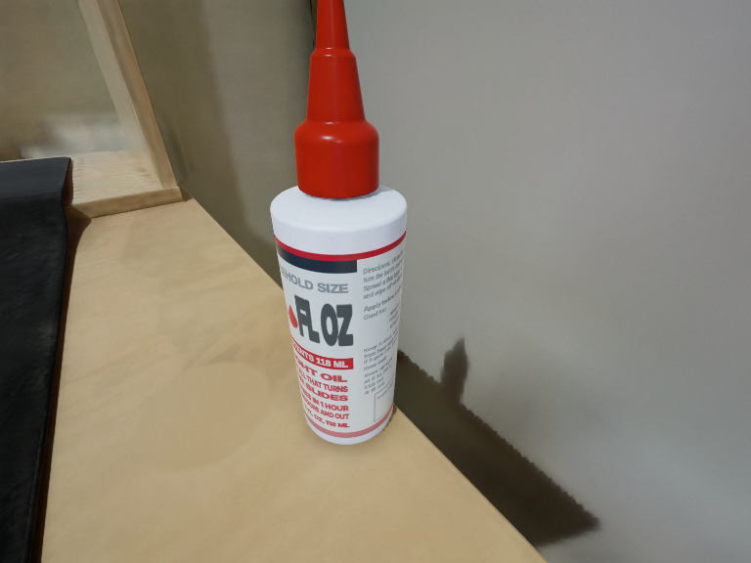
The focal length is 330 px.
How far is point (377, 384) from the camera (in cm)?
12.3
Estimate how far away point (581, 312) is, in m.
0.410
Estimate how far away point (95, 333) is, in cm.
19.4
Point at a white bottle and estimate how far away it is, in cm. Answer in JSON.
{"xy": [316, 253], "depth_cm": 8.8}
